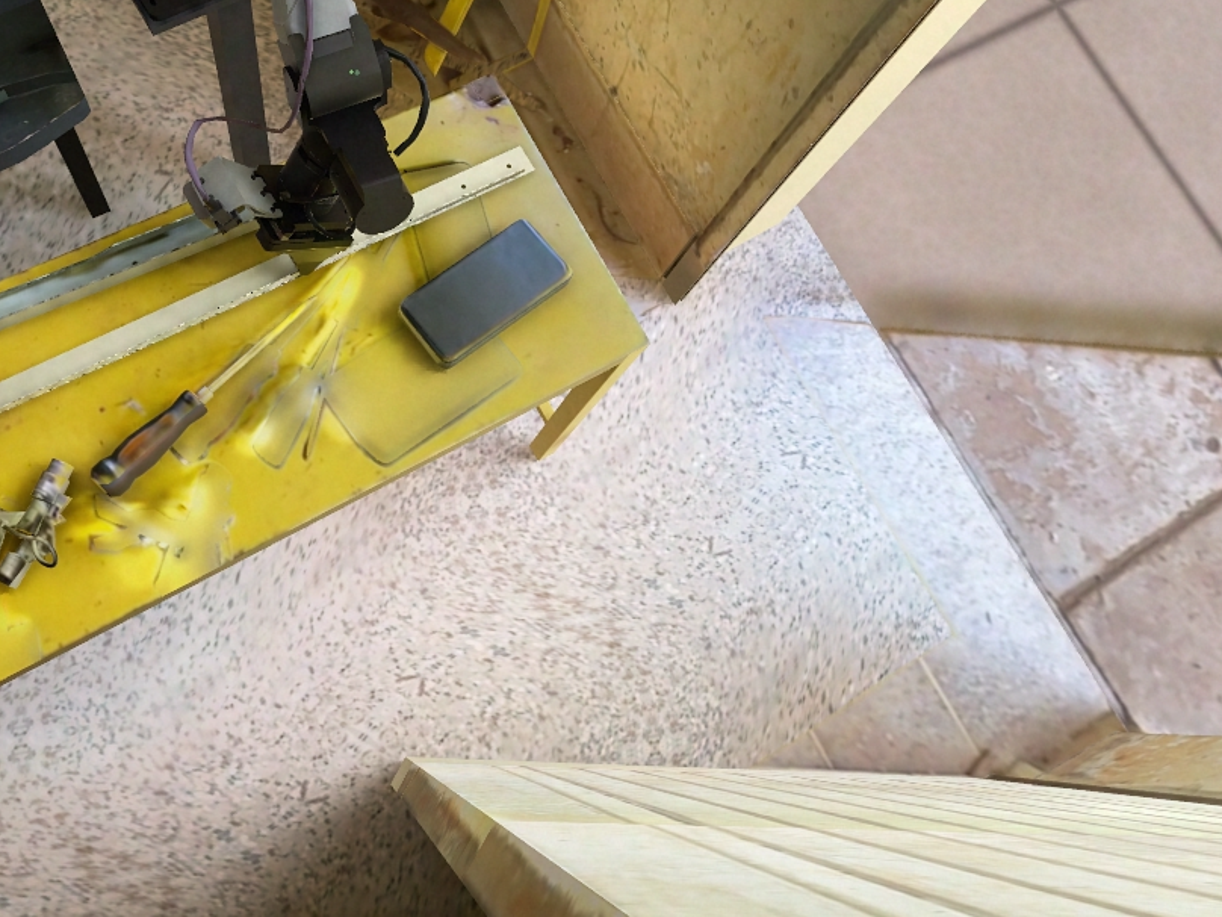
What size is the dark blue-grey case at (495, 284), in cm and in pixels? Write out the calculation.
Physical size ≈ 17.9 cm
Opposite edges: (417, 340), (551, 245)
Apparent size = √((551 − 417)² + (340 − 245)²) = 164 px
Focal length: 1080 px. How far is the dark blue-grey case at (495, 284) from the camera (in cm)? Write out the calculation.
Depth = focal length × physical size / apparent size = 1080 × 17.9 / 164 = 117.9 cm
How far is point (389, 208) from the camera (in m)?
0.95
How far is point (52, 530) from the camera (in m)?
1.02
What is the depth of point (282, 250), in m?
1.02
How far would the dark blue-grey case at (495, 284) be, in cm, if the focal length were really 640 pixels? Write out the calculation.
Depth = focal length × physical size / apparent size = 640 × 17.9 / 164 = 69.9 cm
